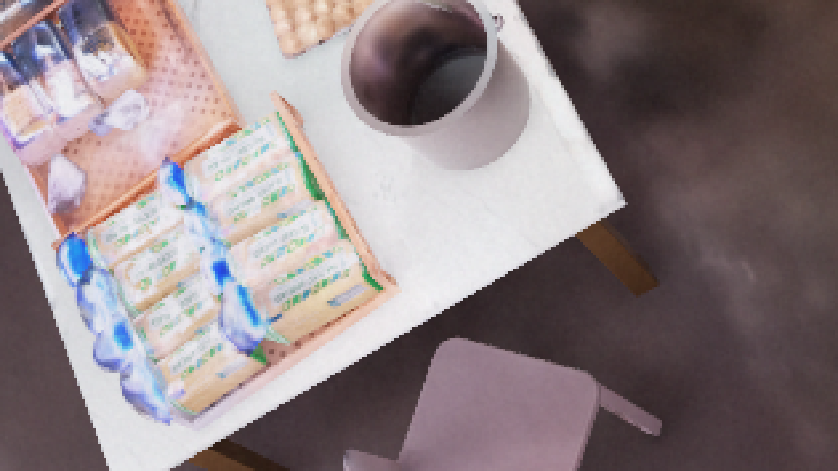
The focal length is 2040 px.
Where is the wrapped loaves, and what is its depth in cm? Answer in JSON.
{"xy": [195, 363], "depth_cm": 414.9}
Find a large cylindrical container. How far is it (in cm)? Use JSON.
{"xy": [464, 73], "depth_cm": 423.3}
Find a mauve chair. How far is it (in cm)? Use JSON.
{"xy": [501, 456], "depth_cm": 420.9}
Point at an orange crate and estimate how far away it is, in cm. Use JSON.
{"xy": [174, 129], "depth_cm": 449.5}
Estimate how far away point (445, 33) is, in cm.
418.3
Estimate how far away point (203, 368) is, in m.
4.137
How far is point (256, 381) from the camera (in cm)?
416.5
